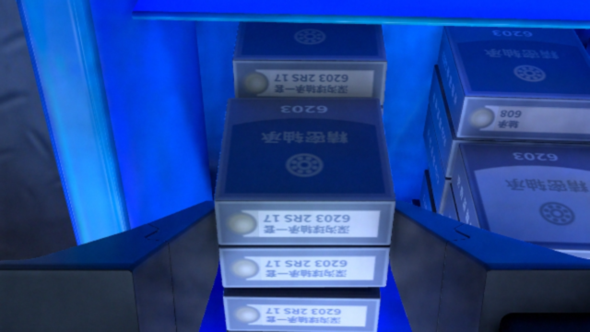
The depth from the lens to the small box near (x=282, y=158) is 0.188 m.
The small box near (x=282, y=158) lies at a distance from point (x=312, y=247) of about 0.025 m.
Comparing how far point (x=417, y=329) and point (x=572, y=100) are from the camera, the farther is point (x=572, y=100).
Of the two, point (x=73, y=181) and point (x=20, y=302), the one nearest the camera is point (x=20, y=302).
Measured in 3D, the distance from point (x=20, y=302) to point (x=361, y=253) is 0.091 m.
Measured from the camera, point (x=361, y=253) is 0.187 m away.
